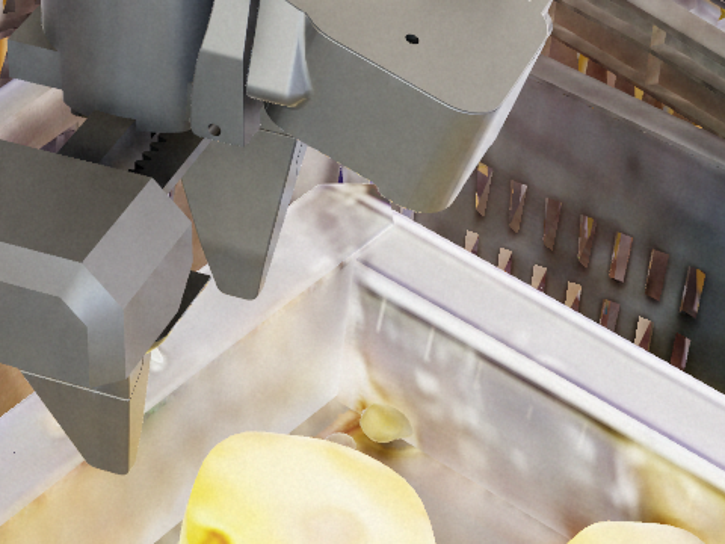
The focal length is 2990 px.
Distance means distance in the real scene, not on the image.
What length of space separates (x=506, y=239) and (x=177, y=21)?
655 mm

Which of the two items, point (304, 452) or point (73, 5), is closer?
point (73, 5)

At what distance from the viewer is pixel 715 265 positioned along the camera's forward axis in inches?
48.39

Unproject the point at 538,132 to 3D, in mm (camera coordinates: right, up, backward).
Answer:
(74, 59, -1251)

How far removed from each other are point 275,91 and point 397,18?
0.031 metres

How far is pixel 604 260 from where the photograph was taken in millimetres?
1262

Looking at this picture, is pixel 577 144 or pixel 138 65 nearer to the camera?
pixel 138 65

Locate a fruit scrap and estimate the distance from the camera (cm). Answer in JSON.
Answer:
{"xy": [385, 420], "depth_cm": 83.9}

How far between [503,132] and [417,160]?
0.624 meters

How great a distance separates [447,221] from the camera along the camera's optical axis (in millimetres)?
1305

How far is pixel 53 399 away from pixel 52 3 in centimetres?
9.5

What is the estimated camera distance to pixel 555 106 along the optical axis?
1.240 meters

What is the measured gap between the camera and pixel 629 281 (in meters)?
1.260

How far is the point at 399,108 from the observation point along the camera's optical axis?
2.082ft

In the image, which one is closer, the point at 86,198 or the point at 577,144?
the point at 86,198

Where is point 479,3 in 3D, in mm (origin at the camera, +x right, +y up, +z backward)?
(26, 59, -658)

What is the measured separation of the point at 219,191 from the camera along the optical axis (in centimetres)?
75.0

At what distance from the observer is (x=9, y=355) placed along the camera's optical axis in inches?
24.45
